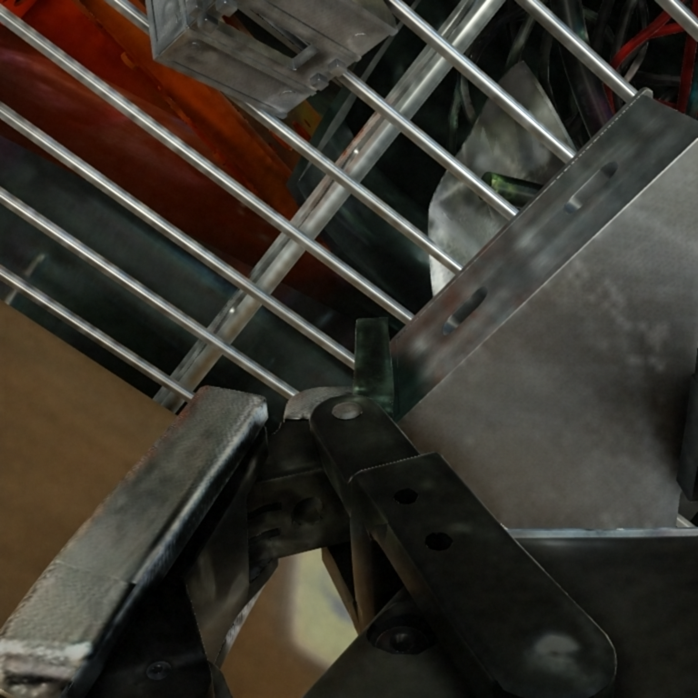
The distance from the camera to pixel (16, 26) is 8 inches.
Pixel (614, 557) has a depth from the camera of 4 inches.
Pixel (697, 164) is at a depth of 5 inches.
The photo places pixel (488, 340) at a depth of 5 inches.
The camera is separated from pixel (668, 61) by 16 inches.
